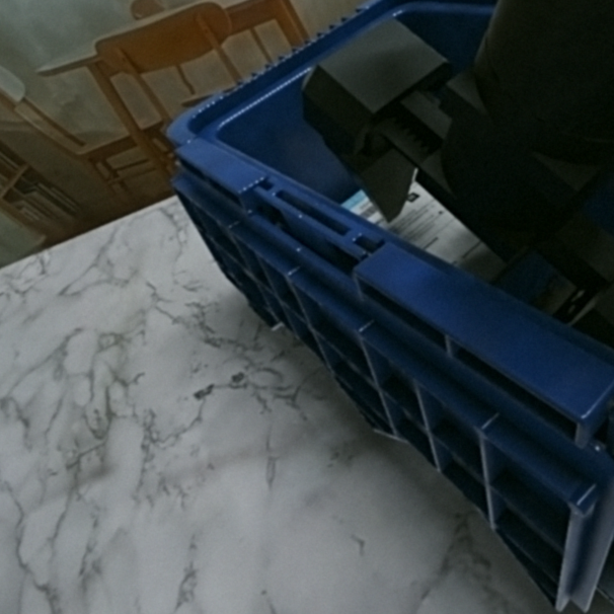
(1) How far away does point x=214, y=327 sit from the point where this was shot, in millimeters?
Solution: 367
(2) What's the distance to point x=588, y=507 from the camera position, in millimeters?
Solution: 97
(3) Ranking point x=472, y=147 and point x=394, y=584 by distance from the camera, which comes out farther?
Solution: point x=394, y=584
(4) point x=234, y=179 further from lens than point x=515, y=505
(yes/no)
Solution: Yes.
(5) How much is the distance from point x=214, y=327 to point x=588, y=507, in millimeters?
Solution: 300
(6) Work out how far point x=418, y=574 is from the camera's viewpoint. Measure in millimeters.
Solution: 214
